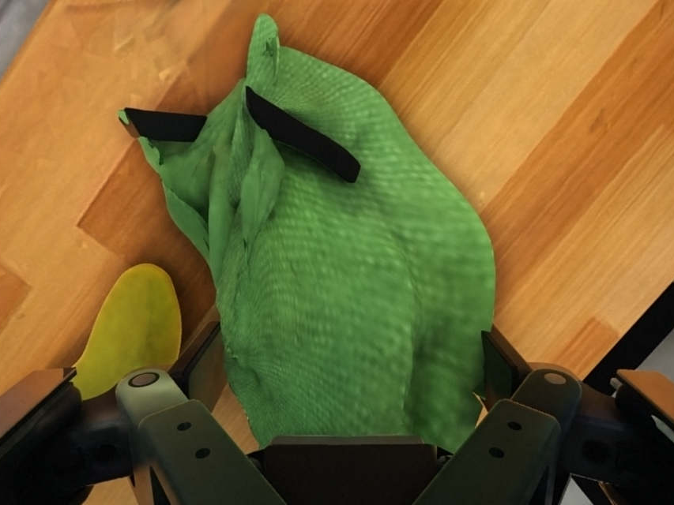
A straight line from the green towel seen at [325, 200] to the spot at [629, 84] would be 121 millimetres long.
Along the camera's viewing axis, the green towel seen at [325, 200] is 128 millimetres out.
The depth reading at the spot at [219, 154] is 126 millimetres.
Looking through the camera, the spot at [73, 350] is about 163 millimetres away.
